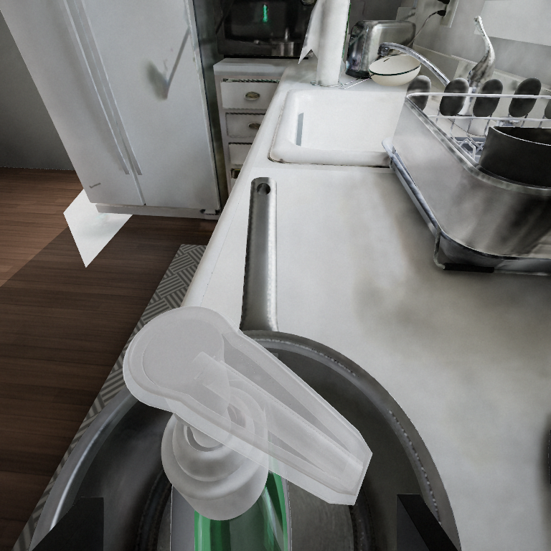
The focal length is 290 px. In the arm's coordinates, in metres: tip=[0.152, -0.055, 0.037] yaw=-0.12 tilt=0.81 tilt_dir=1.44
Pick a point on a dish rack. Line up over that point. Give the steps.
Dish rack: pixel (507, 234)
Spot straight below the gripper: (259, 523)
Error right in the picture ≈ 0.211 m
Error up in the picture ≈ 0.192 m
Picture right, in the arm's axes = (cos(yaw), sin(yaw)) = (cos(-0.12), sin(-0.12)) = (0.993, -0.120)
Picture up, in the arm's axes = (-sin(yaw), cos(yaw)) = (0.120, 0.993)
Move = error right × picture right + error up × picture up = 0.211 × (0.993, -0.120) + 0.192 × (0.120, 0.993) = (0.233, 0.165) m
New position = tip + move = (0.152, -0.055) + (0.233, 0.165) = (0.385, 0.110) m
Length of the move = √(0.233² + 0.165²) = 0.286 m
Lined up already (within 0.02 m)? 0.286 ≥ 0.02, so no
